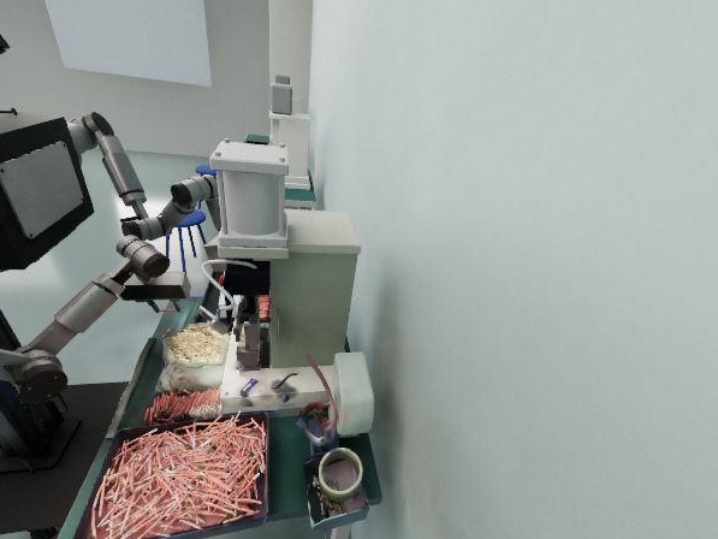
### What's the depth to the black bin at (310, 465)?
I'd estimate 71.1 cm.

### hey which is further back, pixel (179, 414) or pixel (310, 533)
Pixel (310, 533) is the farther one.

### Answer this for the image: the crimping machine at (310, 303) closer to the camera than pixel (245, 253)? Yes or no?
No

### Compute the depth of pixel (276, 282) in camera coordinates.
72.5 cm or so.

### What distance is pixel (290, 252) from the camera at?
About 68.8 cm from the camera.

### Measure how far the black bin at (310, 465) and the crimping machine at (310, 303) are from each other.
Approximately 35.3 cm.

